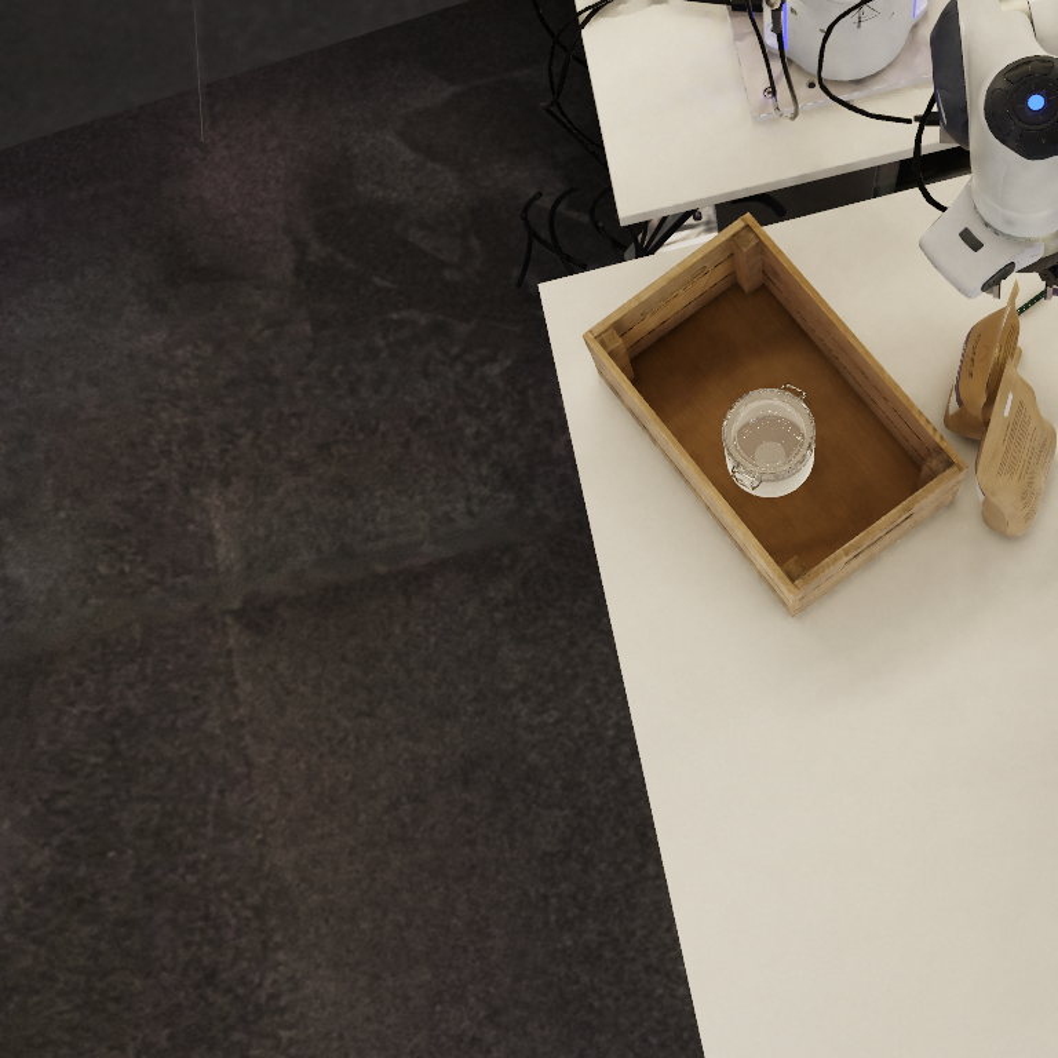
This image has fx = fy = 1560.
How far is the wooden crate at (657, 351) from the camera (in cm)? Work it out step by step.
True size: about 36.9 cm
Edges: (666, 272), (886, 549)
Size in pixels = sqrt((886 - 666)^2 + (549 - 272)^2) = 354 px
Distance = focal length * true size / size in pixels = 1560 * 36.9 / 354 = 162.6 cm
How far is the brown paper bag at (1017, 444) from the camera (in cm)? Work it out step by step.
True size: about 15.8 cm
Edges: (992, 530), (1034, 391)
Size in pixels = sqrt((1034 - 992)^2 + (530 - 391)^2) = 145 px
Distance = focal length * true size / size in pixels = 1560 * 15.8 / 145 = 170.0 cm
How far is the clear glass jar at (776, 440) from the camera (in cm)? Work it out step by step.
True size: about 9.6 cm
Edges: (724, 452), (815, 432)
Size in pixels = sqrt((815 - 724)^2 + (452 - 432)^2) = 93 px
Distance = focal length * true size / size in pixels = 1560 * 9.6 / 93 = 161.0 cm
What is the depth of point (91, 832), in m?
2.525
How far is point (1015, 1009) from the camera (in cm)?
156.2
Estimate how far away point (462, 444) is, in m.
2.565
